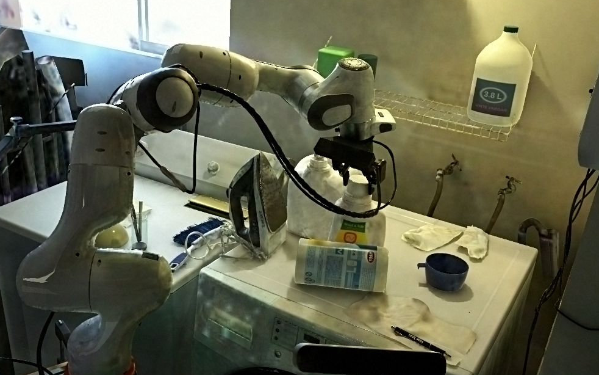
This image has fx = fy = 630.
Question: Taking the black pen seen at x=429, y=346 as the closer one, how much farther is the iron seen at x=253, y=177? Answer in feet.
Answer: 0.9

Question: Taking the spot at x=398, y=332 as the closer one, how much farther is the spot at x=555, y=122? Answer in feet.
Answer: 1.9

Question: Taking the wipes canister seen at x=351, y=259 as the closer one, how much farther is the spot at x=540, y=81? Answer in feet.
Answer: 1.4

